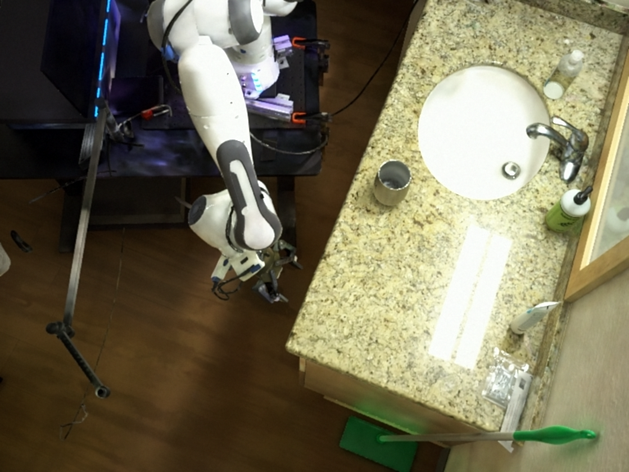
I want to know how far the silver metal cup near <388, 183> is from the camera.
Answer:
approximately 159 centimeters
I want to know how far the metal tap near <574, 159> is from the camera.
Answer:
approximately 160 centimeters
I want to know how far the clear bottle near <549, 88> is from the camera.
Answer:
approximately 168 centimeters
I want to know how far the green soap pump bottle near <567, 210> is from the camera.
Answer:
approximately 146 centimeters
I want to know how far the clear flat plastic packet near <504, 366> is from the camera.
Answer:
approximately 144 centimeters
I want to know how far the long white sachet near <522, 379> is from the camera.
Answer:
approximately 143 centimeters
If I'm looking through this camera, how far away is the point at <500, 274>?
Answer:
approximately 152 centimeters
